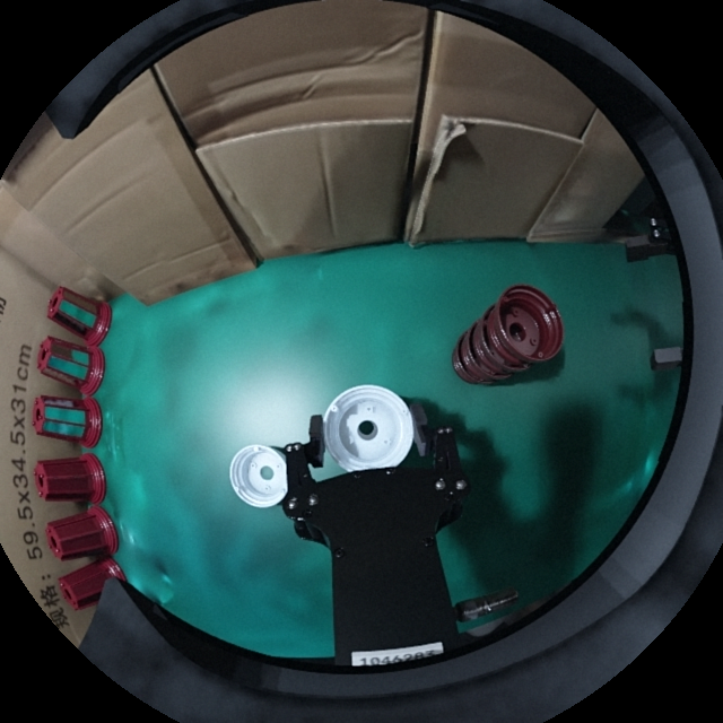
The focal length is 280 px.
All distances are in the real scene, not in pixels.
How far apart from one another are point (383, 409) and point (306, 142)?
0.700ft

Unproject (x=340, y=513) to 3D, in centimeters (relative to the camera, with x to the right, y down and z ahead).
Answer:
(-0.9, 6.7, 11.1)

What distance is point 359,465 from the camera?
18.0 centimetres

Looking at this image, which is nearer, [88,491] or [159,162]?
[159,162]

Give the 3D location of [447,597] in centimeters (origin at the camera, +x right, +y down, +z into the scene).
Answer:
(3.1, 8.5, 7.2)

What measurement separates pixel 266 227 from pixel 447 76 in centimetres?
22.5

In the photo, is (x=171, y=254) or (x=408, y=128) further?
(x=171, y=254)

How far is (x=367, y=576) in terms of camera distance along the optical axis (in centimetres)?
8.4

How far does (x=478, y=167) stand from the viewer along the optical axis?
0.669 feet

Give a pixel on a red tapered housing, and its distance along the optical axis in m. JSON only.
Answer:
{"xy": [103, 540], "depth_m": 0.201}

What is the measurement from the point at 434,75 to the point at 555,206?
254mm

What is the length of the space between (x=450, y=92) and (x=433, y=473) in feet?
0.87

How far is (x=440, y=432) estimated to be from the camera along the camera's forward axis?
6.14 inches

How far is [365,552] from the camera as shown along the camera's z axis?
93 mm

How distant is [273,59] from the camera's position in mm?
96

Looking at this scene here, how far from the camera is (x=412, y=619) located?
66 millimetres

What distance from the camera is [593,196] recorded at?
0.24 metres

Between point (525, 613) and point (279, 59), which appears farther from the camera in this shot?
point (525, 613)
